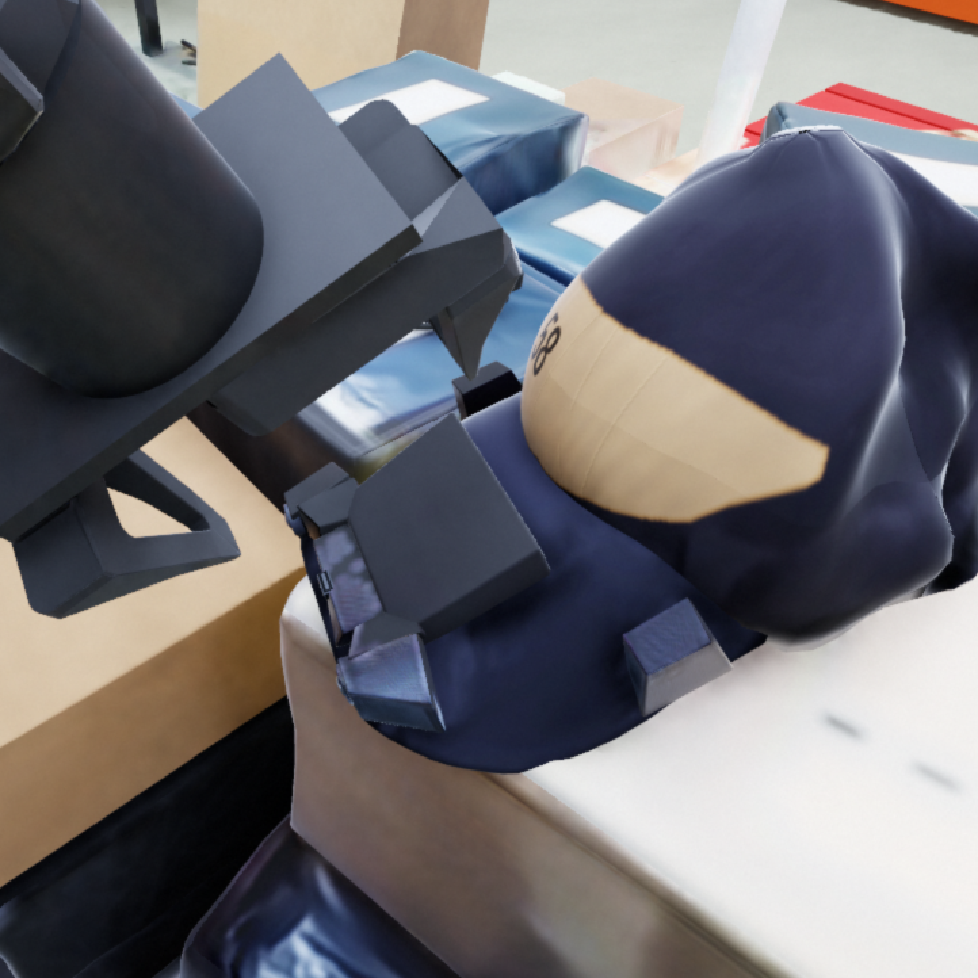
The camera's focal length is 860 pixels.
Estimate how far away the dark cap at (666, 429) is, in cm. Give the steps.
True span ≈ 14.6 cm
Edges: (592, 261), (762, 644)
Apparent span = √((762 − 592)² + (644 − 261)²) = 419 px
Distance from the camera = focal length × true span ÷ apparent span = 860 × 14.6 ÷ 419 = 30.0 cm
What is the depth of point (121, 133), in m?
0.134
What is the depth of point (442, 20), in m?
1.716
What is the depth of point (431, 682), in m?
0.287
